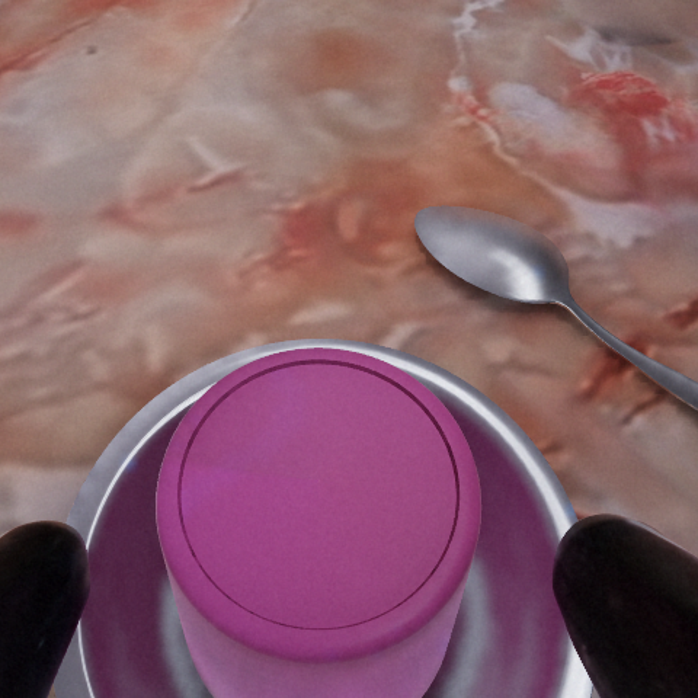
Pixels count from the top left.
Q1. For a straight-on approach to the silver spoon at (474, 246), what lateral and vertical repositioning does the gripper need first?
A1. 2.4 in right and 0.7 in up

Q2. Sideways move to line up with point (2, 19), please.
A2. 7.0 in left

Q3. left or right of the jaws: point (6, 397)
A3. left

Q4. Quick check: fingertips to point (2, 19), along the approach axis, how far?
A4. 12.1 in

